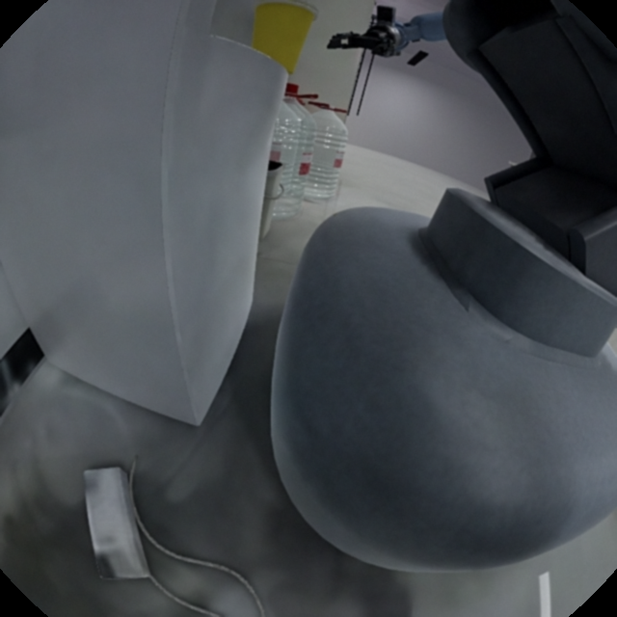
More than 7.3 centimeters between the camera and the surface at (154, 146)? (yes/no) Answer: yes
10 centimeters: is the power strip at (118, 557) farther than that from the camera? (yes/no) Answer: yes
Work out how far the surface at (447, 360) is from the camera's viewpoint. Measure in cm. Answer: 15.9
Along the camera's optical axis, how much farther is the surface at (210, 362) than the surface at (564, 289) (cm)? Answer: 17.9
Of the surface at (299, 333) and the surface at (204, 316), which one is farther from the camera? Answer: surface at (204, 316)
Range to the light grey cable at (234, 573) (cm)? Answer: 20.2
